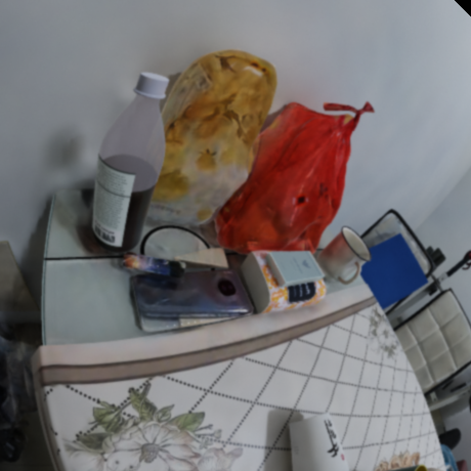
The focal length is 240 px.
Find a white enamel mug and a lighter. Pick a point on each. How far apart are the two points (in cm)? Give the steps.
White enamel mug: at (334, 261), depth ≈ 45.0 cm
Lighter: at (174, 271), depth ≈ 30.2 cm
Offset in the image plane ≈ 30.1 cm
Depth offset = 45.0 − 30.2 = 14.8 cm
Total distance = √(offset in the image plane² + depth offset²) = √(30.1² + 14.8²) = 33.5 cm
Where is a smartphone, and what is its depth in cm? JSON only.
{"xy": [191, 294], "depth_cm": 30.4}
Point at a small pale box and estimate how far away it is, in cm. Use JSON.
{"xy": [285, 274], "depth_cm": 32.5}
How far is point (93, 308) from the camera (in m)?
0.247
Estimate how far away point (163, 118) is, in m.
0.265
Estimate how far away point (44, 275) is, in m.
0.240
